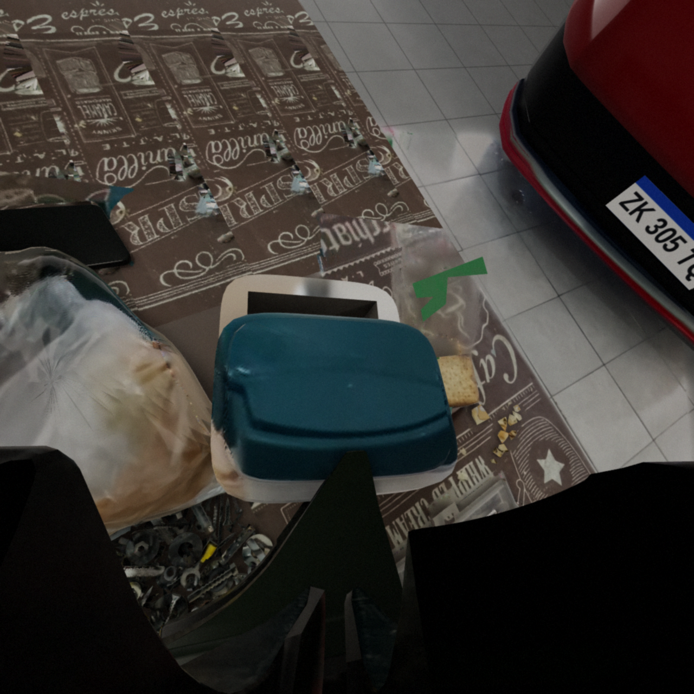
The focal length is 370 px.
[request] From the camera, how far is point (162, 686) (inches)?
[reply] Around 0.9 in.
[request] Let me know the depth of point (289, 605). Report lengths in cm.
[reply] Around 8.3 cm.
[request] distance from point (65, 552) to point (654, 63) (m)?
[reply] Around 1.660 m.
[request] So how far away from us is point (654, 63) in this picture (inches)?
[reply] Around 43.0 in.
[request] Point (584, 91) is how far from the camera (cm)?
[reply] Around 124.9 cm.
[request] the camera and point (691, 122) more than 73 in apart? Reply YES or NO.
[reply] NO.
